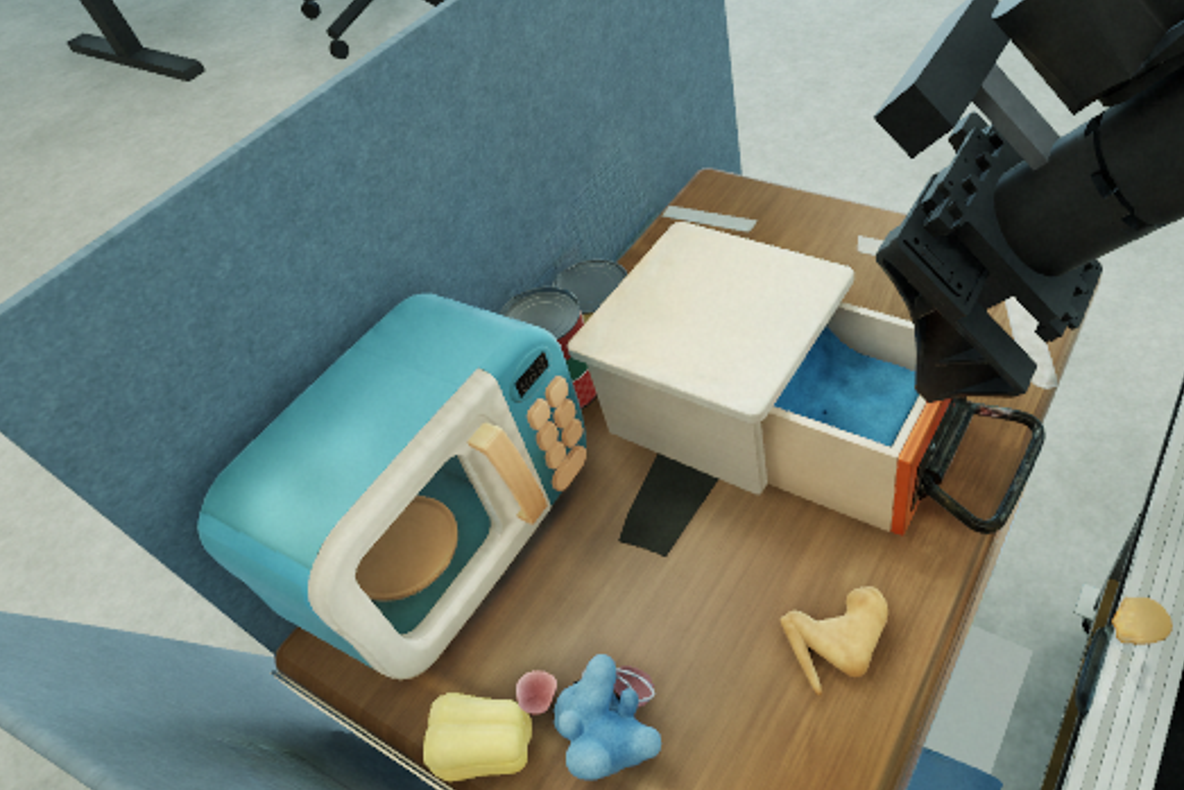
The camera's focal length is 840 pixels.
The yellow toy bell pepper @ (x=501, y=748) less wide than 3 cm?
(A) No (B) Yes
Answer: A
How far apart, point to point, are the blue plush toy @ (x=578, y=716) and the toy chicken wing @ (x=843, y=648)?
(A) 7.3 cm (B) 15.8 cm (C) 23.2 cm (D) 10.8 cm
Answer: B
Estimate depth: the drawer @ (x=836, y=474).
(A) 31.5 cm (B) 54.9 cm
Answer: B
